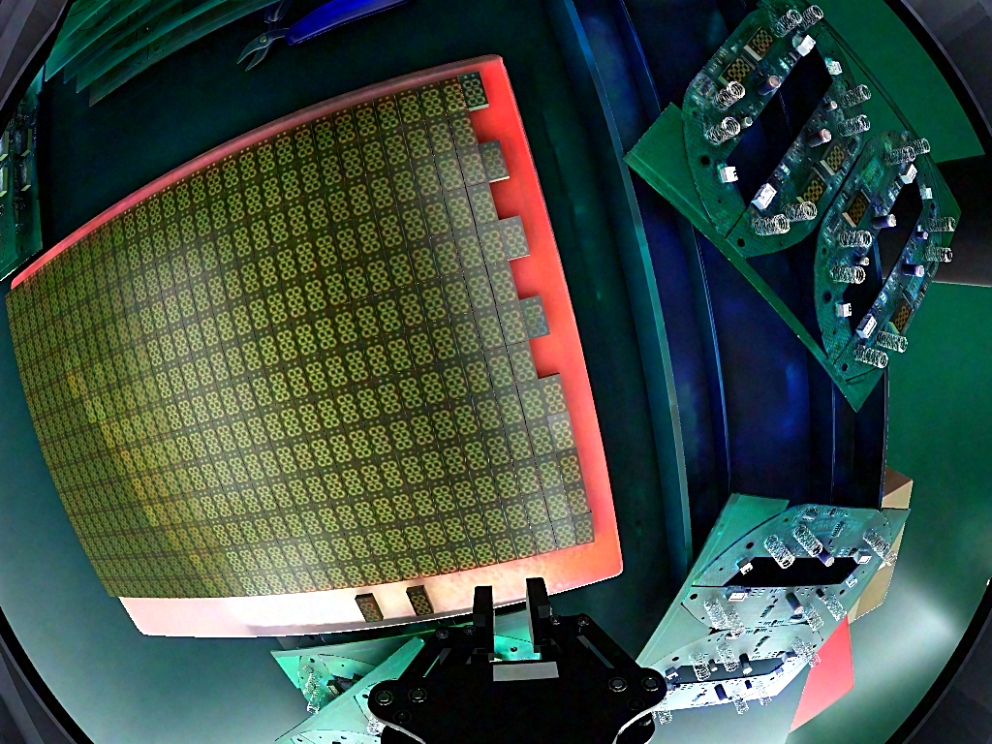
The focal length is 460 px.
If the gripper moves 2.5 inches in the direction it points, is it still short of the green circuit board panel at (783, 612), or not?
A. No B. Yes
A
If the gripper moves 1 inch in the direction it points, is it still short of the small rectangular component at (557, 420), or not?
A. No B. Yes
B
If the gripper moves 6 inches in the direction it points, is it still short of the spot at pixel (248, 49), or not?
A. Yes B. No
B
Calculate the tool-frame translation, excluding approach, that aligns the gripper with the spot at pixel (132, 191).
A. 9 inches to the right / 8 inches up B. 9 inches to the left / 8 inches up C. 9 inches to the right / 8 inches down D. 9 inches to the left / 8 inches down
B
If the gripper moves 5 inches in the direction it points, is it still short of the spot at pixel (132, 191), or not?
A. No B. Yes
A
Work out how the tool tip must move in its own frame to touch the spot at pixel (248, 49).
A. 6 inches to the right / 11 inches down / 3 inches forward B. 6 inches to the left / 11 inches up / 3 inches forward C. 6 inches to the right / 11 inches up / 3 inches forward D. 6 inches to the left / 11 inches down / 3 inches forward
B
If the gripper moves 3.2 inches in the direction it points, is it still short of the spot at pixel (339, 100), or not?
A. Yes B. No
B
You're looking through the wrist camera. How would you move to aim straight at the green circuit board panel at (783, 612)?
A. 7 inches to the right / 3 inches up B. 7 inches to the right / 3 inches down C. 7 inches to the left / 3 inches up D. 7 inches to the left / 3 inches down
B
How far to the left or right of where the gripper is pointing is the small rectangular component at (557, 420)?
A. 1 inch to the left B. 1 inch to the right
B
